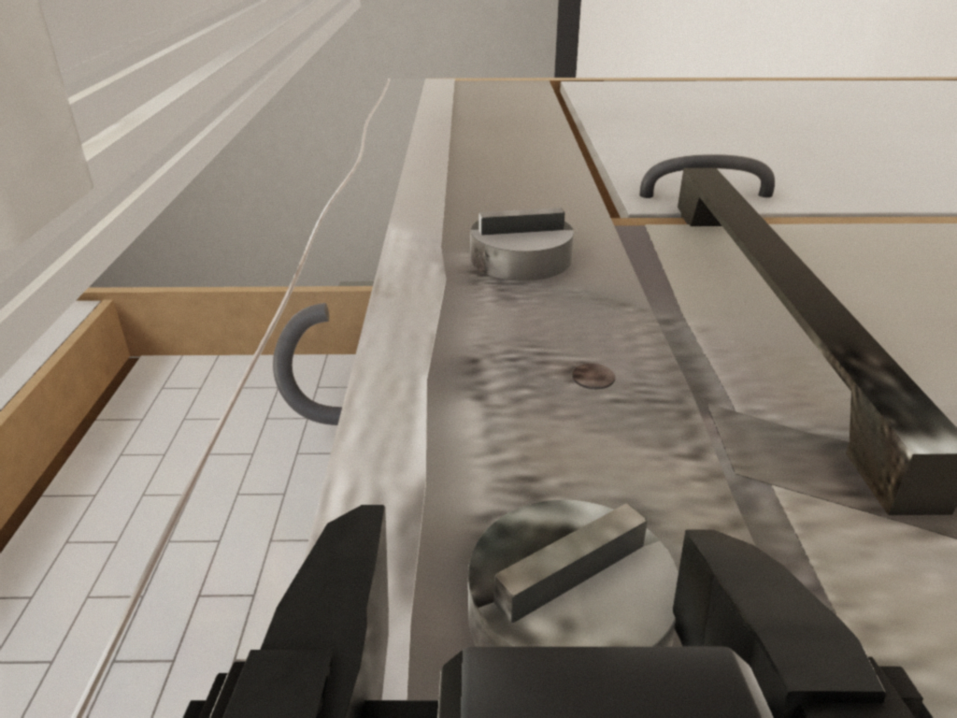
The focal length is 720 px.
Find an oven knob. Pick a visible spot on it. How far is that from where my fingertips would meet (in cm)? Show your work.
Where the fingertips would meet: pixel (537, 560), depth ~ 13.4 cm
Oven knob: pixel (540, 230), depth ~ 29.3 cm
Ahead = object depth - fingertip depth = 29.3 - 13.4 = 15.9 cm
Right of the fingertips ~ 1.4 cm
Down from the fingertips ~ -8.9 cm
Straight-line distance = sqrt(ahead**2 + right**2 + down**2) = sqrt(15.9**2 + 1.4**2 + (-8.9)**2) = 18.3 cm
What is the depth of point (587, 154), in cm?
63.6
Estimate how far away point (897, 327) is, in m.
0.25
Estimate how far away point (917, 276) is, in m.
0.29
